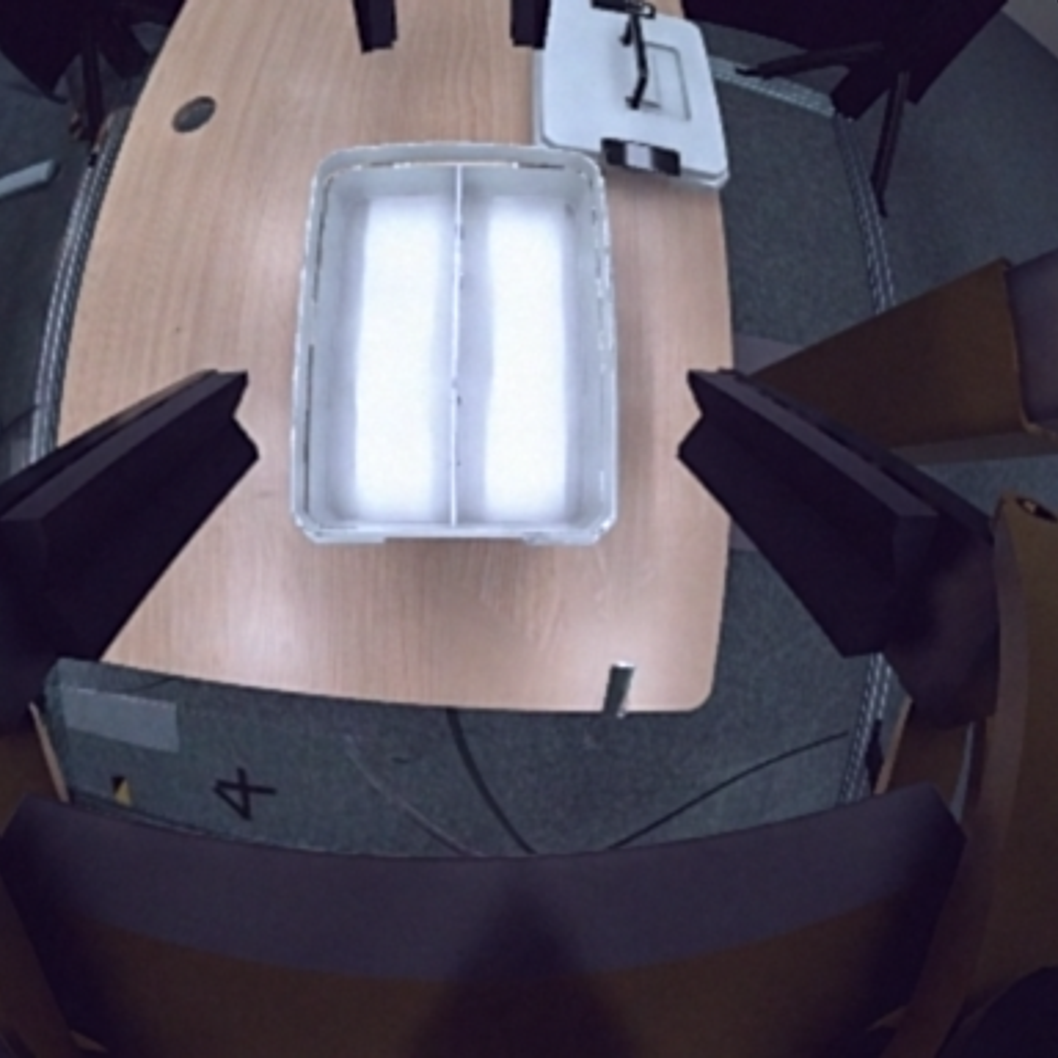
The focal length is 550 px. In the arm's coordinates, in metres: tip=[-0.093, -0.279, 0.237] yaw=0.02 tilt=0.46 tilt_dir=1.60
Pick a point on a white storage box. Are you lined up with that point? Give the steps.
White storage box: pixel (301, 378)
Spot straight below the gripper: (467, 459)
Error right in the picture ≈ -0.087 m
Error up in the picture ≈ 0.041 m
Picture right, in the arm's axes = (cos(yaw), sin(yaw)) = (cos(0.02), sin(0.02)) = (1.000, 0.020)
Picture up, in the arm's axes = (-sin(yaw), cos(yaw)) = (-0.020, 1.000)
Move = error right × picture right + error up × picture up = -0.087 × (1.000, 0.020) + 0.041 × (-0.020, 1.000) = (-0.088, 0.039) m
Target = tip + move = (-0.093, -0.279) + (-0.088, 0.039) = (-0.181, -0.240) m
Distance to move = √((-0.088)² + 0.039²) = 0.096 m
Lined up (within 0.02 m)? 0.096 ≥ 0.02, so no
